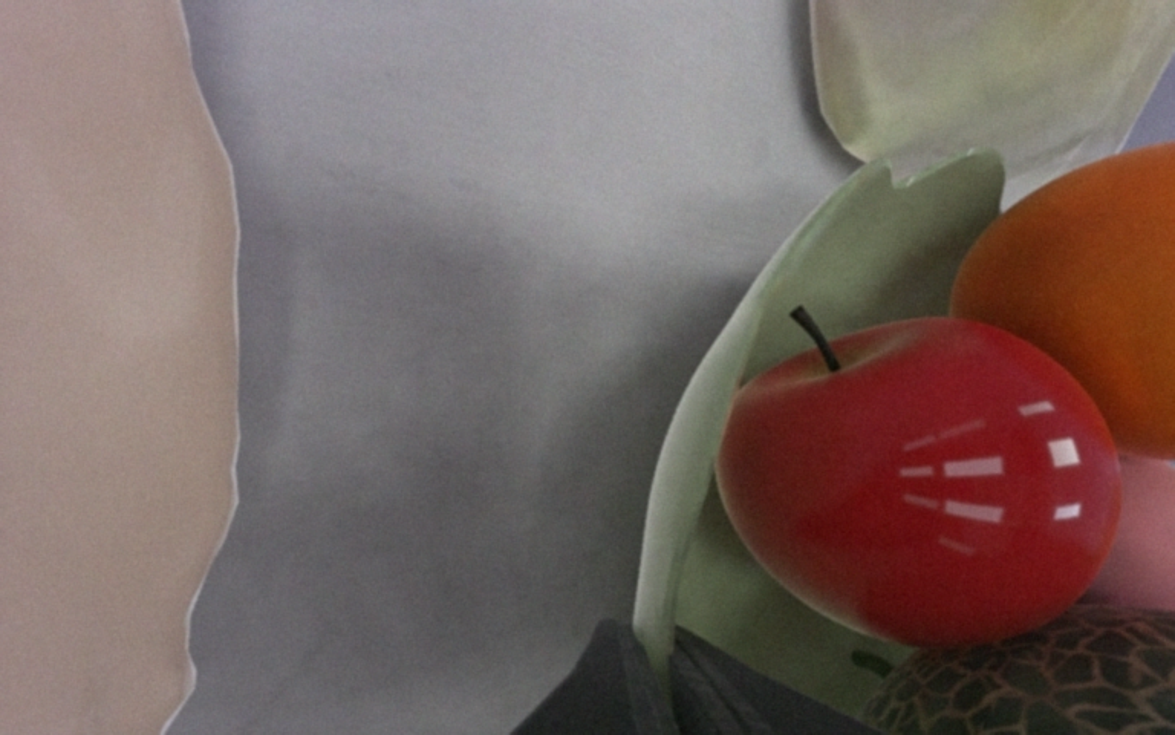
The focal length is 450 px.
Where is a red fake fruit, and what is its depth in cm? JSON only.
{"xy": [900, 450], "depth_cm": 7.8}
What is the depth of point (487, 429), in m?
0.109
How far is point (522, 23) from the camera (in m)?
0.123
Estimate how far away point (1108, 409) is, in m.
0.096
